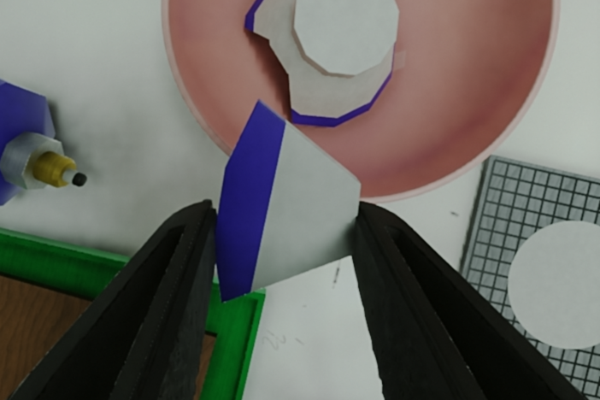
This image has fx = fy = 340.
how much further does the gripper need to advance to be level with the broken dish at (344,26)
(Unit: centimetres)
9.4 centimetres
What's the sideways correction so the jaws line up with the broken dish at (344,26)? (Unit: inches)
right by 1.1 inches
